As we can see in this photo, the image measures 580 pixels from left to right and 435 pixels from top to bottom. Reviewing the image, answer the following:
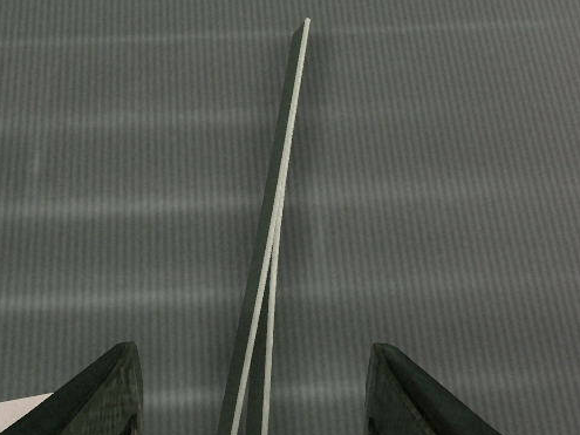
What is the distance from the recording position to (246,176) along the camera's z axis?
0.368 feet

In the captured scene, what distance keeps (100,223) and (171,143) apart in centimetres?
2.6

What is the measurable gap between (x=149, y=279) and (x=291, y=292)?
0.108 feet

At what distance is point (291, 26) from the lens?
124mm

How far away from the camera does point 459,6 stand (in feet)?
0.425

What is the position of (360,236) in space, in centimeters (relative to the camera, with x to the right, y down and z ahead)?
(1.7, 0.4, 11.1)

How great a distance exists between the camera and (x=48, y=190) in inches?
4.22

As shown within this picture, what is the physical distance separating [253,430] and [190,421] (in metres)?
0.014

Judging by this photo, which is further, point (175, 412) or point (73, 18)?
point (73, 18)

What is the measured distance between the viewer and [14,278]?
101 mm

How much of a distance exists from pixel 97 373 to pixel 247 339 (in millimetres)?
36

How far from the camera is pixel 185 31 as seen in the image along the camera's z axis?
0.121 meters

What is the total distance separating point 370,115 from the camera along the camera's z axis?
0.119 m

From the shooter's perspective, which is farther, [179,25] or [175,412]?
[179,25]

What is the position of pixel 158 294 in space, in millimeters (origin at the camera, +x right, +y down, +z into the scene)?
(-30, 18, 103)

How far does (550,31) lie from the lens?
130mm

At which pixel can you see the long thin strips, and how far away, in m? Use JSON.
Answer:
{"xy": [261, 289], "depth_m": 0.099}
